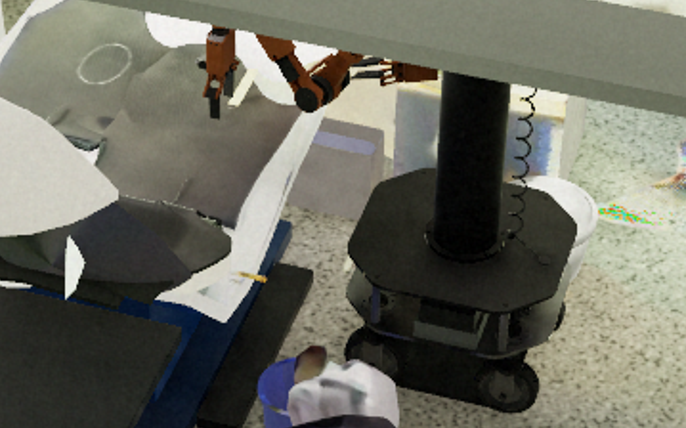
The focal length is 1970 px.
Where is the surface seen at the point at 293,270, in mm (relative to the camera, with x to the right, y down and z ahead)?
(-130, 147, 5155)

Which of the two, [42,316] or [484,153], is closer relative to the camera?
[42,316]

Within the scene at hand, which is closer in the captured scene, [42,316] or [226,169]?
[42,316]

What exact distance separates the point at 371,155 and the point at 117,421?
69.48 inches

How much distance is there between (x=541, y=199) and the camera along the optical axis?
482.2 centimetres

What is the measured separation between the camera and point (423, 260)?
4.64 meters

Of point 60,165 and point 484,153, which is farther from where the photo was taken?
point 484,153

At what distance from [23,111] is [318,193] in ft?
5.92

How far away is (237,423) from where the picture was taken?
15.521ft

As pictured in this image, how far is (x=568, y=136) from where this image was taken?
530.1cm

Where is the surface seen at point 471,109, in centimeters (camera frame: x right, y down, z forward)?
(28.4, -23.1, 437.1)

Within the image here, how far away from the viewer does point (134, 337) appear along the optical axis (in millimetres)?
3777

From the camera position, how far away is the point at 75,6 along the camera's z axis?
4.82 metres

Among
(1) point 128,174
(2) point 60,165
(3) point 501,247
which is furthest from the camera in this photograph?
(3) point 501,247

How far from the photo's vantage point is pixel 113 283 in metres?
3.74

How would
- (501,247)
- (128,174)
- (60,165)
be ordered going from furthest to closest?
(501,247), (128,174), (60,165)

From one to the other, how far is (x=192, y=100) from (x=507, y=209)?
2.709 ft

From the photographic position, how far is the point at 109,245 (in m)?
3.71

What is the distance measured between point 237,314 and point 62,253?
1310 millimetres

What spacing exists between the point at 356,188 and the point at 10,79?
109.9cm

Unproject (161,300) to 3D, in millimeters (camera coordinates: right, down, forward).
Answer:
(-379, 181, 4114)

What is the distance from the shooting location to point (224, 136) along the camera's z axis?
444.3 cm

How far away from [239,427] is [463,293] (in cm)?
64.9
